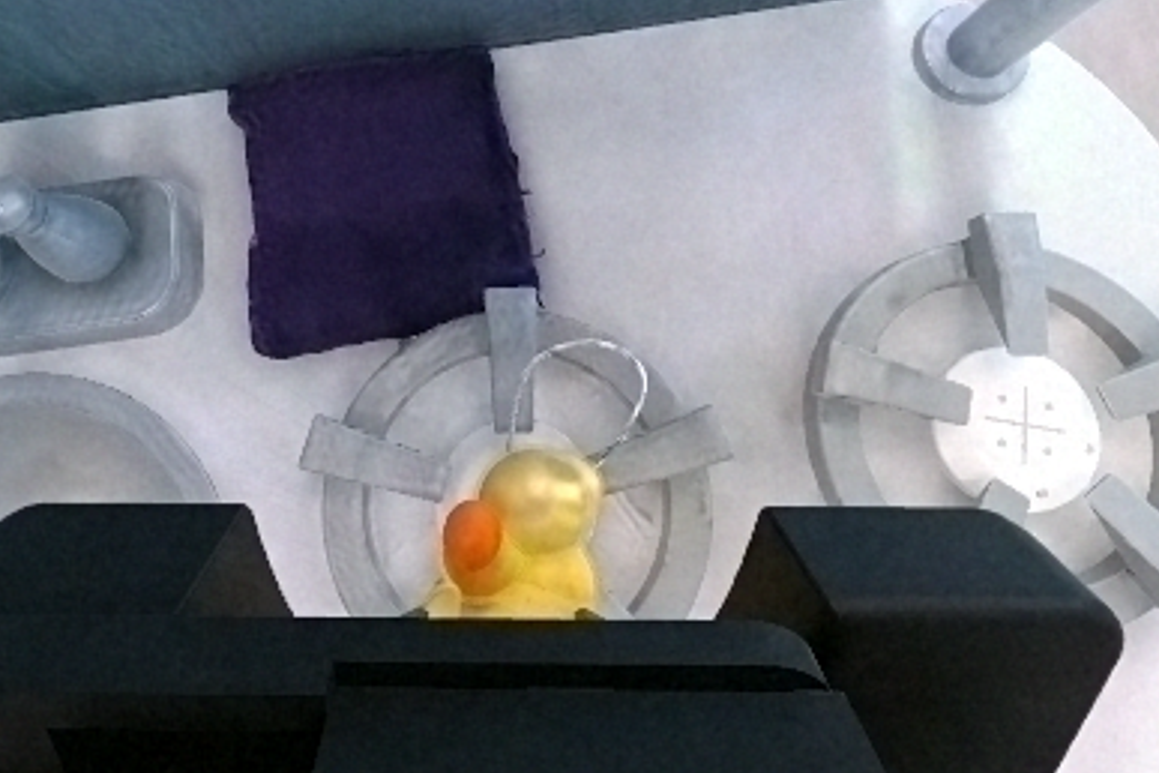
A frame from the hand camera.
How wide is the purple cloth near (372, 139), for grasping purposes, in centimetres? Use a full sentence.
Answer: Width-wise, the purple cloth near (372, 139) comes in at 10.5 cm.
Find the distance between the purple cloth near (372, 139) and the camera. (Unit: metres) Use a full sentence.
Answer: The purple cloth near (372, 139) appears at a camera distance of 0.241 m.
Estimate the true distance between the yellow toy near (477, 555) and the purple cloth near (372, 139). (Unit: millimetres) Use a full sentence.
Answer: The estimated distance from the purple cloth near (372, 139) to the yellow toy near (477, 555) is 164 mm.
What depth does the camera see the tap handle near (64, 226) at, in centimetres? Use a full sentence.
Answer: Measured from the camera, the tap handle near (64, 226) is 20.1 cm away.
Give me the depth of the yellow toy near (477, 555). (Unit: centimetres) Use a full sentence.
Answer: In camera coordinates, the yellow toy near (477, 555) has a depth of 13.3 cm.
